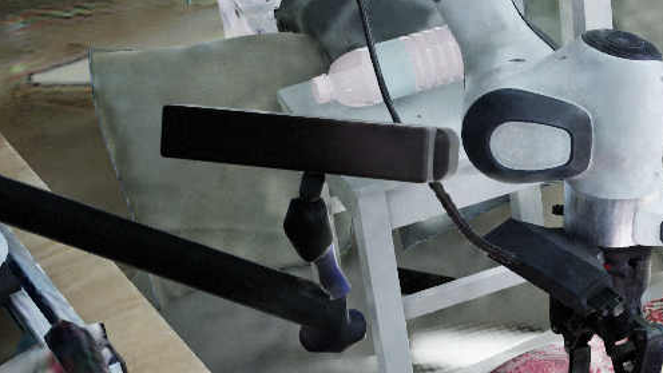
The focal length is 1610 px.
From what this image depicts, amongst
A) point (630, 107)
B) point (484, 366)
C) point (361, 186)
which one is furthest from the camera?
point (484, 366)

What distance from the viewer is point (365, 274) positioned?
1.630 m

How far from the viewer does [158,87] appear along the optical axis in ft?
6.579

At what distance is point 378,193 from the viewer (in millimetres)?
1572

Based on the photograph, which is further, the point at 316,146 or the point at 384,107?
the point at 384,107

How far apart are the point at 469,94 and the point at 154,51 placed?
74.5 centimetres

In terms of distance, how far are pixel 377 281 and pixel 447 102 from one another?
21.4 cm

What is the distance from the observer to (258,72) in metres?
2.001

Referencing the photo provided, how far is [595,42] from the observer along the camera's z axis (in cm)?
134.2

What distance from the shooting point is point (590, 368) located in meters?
1.526

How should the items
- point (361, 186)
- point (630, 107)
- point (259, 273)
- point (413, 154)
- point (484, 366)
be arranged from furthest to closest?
point (484, 366) → point (361, 186) → point (630, 107) → point (259, 273) → point (413, 154)

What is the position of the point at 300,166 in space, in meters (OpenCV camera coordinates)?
(-0.017, -0.011, 0.890)

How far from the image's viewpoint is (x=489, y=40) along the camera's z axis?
144.8 cm

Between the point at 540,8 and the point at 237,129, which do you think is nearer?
the point at 237,129

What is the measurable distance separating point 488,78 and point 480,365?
41.5 centimetres

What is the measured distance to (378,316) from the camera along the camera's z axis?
1637 millimetres

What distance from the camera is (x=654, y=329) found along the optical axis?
140.9cm

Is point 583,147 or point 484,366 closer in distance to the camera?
point 583,147

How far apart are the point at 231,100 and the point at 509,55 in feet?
2.099

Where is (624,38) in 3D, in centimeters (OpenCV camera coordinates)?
(24.9, -12.6, 136.2)

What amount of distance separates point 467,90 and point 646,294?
1.322ft

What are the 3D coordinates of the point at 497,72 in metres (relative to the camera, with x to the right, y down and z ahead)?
(0.143, -0.098, 1.381)

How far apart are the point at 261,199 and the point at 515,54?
2.006 ft
